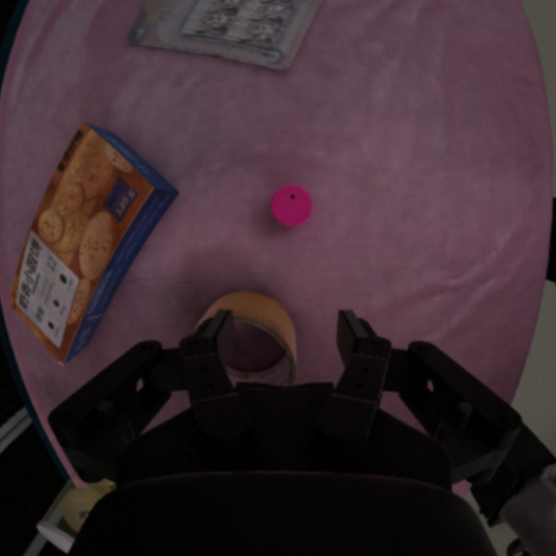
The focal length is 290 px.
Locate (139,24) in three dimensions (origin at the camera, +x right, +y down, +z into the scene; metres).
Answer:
(-0.141, -0.250, 0.187)

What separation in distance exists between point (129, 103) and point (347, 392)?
0.930ft

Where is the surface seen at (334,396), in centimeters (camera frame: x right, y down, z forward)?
(1.4, 2.9, 6.7)

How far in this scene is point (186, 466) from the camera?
0.174 feet

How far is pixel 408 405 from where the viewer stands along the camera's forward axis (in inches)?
3.98

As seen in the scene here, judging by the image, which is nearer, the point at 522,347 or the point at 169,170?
the point at 169,170

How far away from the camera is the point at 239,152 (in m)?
0.220

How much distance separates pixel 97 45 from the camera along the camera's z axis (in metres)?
0.194

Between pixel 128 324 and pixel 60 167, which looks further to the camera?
pixel 128 324

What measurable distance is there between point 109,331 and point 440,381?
292 millimetres

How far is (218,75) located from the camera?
0.670 feet

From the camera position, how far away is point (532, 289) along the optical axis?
9.21 inches

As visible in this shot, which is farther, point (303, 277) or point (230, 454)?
point (303, 277)

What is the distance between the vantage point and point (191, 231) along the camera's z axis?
0.237 m

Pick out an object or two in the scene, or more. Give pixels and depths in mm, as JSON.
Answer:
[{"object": "pink cup", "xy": [288, 200], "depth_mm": 183}]

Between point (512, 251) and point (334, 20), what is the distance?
0.926ft

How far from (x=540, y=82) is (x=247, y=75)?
329 millimetres

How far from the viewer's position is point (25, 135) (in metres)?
0.217
